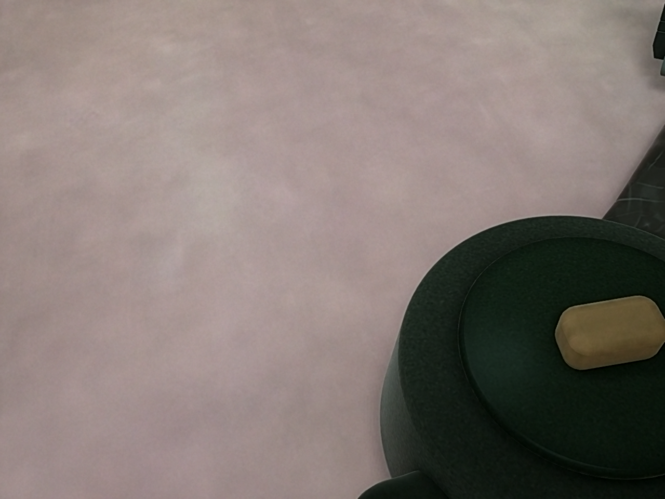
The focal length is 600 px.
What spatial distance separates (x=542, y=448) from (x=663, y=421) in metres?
0.025

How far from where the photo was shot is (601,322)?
12.3 cm

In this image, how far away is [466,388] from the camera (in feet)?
0.444

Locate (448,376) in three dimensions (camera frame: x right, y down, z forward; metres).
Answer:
(0.026, 0.029, 0.138)

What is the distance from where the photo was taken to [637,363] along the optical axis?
127 millimetres

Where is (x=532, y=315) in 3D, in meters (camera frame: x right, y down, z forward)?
(0.045, 0.015, 0.137)

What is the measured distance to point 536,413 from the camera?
0.125 m

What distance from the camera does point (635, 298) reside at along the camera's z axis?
126mm

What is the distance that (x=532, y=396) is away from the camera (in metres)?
0.127

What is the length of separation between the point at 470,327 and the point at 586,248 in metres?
0.037

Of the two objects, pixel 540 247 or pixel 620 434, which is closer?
pixel 620 434

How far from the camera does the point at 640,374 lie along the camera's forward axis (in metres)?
0.126

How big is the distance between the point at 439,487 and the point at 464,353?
0.100 ft

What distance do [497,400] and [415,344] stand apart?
0.024 m

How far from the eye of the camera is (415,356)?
14.3cm

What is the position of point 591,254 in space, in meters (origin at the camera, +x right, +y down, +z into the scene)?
(0.063, 0.001, 0.147)

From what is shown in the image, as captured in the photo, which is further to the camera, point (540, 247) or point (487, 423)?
point (540, 247)

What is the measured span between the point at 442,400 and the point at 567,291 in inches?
1.51

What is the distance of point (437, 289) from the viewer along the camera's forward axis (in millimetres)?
153

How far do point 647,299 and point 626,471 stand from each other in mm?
35

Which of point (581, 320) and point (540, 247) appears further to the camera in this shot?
point (540, 247)
